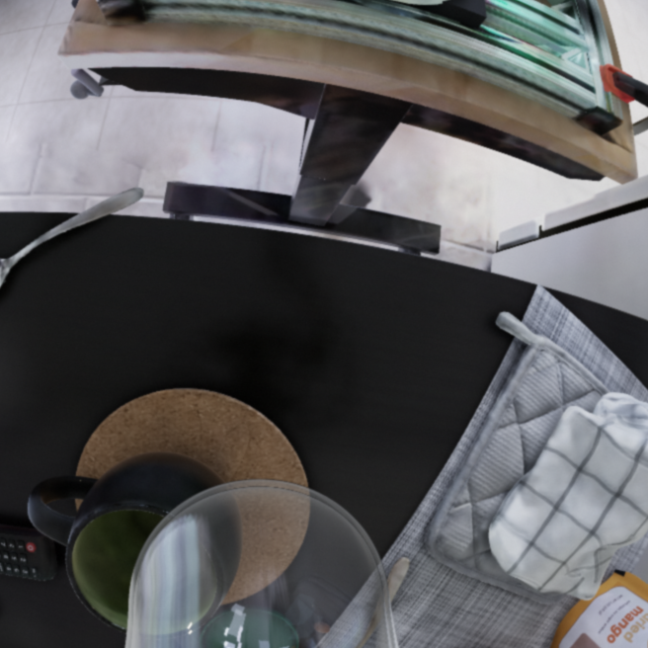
The distance between the lens and the point at (598, 427) is 0.302 m.
The camera is separated from the white checked cloth at pixel (556, 531) by 0.295 m.
The white checked cloth at pixel (556, 531) and the point at (328, 419) sit about 0.213 m from each other.
